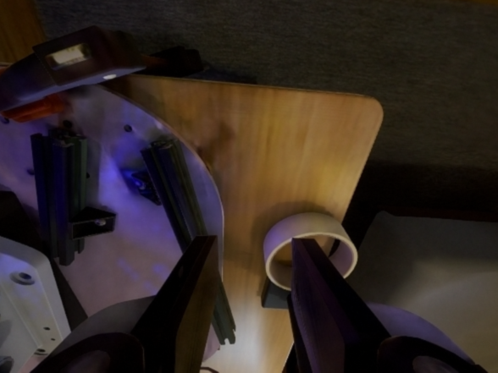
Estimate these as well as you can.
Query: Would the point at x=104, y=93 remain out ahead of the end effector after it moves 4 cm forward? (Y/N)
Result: Y
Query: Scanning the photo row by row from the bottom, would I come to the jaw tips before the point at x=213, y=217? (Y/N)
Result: Y
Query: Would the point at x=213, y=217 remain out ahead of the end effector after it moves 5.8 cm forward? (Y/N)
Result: Y
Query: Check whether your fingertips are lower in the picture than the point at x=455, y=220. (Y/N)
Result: Y
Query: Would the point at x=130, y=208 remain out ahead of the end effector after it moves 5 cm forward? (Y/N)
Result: Y
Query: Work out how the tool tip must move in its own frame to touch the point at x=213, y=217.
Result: Left by 35 mm; down by 19 mm; forward by 104 mm
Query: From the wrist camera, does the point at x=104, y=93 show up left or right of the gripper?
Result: Left
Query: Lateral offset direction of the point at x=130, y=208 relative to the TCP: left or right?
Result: Left
